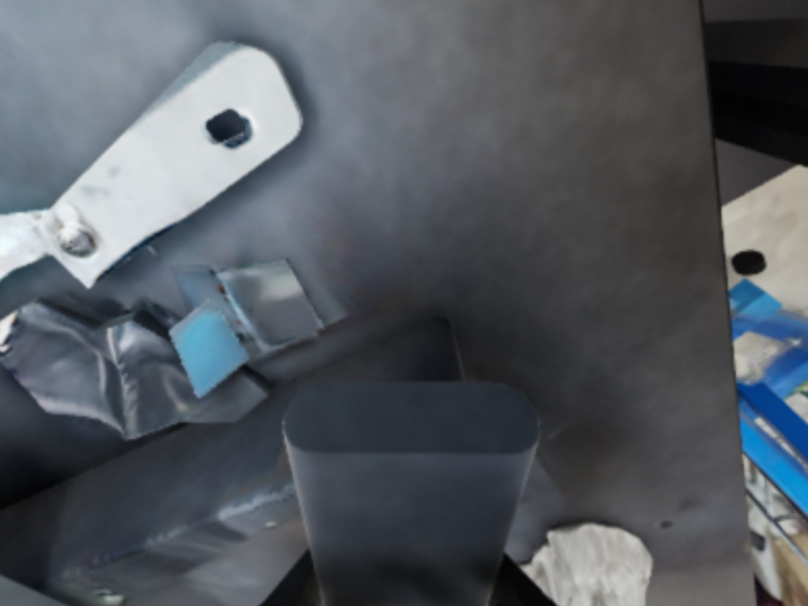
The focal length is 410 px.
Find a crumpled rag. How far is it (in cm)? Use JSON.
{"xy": [582, 553], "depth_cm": 23.1}
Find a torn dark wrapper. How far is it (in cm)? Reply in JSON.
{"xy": [110, 384], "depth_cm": 16.8}
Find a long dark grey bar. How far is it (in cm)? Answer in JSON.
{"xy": [429, 475], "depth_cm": 7.6}
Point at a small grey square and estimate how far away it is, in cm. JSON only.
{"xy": [295, 316], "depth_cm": 16.3}
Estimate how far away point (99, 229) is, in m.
0.135
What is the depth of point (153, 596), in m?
0.161
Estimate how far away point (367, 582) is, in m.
0.101
